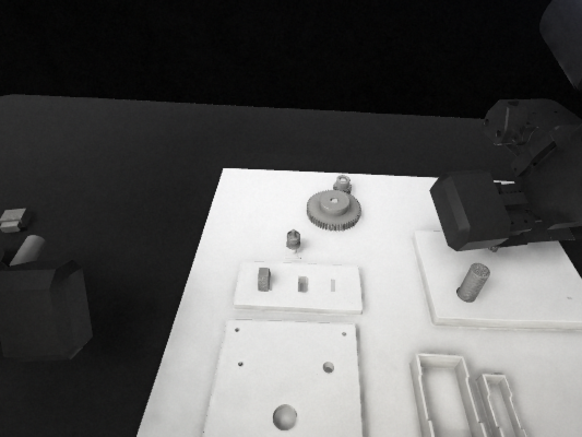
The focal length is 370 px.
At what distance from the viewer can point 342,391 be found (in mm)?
275

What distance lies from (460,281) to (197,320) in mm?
245

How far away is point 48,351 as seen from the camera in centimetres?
23.5

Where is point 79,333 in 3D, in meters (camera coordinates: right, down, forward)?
(-0.137, 0.075, 0.247)

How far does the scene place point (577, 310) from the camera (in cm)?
31.7

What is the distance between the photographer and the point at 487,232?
0.263 meters

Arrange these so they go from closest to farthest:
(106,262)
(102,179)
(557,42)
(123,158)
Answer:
(557,42) < (106,262) < (102,179) < (123,158)

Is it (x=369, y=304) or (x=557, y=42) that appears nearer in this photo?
(x=557, y=42)

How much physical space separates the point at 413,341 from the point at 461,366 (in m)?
0.043

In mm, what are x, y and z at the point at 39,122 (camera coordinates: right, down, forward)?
(-381, -145, 581)

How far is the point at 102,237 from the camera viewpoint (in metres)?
0.410

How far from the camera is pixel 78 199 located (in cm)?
45.5

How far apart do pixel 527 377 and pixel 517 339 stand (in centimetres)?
3.4

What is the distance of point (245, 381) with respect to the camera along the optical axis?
282mm

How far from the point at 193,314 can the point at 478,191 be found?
26.0 cm

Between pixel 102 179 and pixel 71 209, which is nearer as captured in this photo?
pixel 71 209

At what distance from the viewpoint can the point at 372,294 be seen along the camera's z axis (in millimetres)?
347
